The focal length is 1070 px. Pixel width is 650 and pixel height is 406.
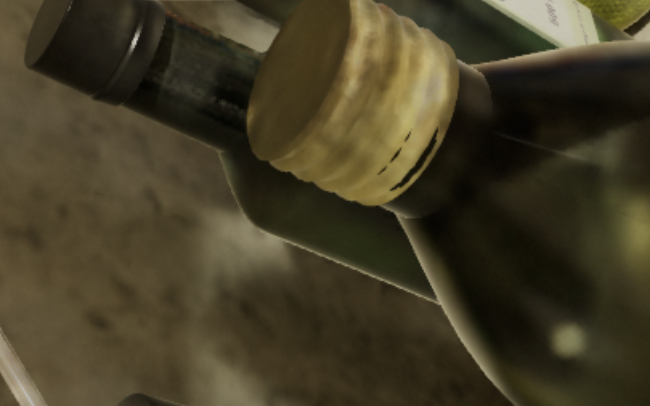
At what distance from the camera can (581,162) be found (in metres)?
0.195

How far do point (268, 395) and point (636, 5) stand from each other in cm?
27.7

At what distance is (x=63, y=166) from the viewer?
32.0 centimetres

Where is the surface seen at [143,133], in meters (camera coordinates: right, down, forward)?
(-0.058, -0.022, 0.347)

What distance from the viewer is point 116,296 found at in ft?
1.005

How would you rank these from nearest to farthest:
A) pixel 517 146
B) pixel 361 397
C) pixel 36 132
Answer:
pixel 517 146, pixel 36 132, pixel 361 397

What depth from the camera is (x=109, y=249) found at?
314 mm

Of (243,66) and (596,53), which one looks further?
(243,66)

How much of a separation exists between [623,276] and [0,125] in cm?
19.4

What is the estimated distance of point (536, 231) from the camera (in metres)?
0.196

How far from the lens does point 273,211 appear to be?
305mm

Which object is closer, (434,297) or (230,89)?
(230,89)

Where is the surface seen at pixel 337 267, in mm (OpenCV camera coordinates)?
(4, 22, 370)

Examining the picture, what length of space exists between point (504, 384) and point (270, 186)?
101mm

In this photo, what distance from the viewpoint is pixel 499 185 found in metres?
0.196

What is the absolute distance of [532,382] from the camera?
215 mm

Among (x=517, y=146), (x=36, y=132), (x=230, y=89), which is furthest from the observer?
(x=36, y=132)

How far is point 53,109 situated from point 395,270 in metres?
0.115

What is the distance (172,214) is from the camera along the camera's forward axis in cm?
33.6

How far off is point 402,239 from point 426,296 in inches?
1.16

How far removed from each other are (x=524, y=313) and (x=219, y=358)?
135 mm

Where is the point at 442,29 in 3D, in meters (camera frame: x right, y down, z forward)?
(0.046, -0.069, 0.420)

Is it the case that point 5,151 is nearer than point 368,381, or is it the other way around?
point 5,151
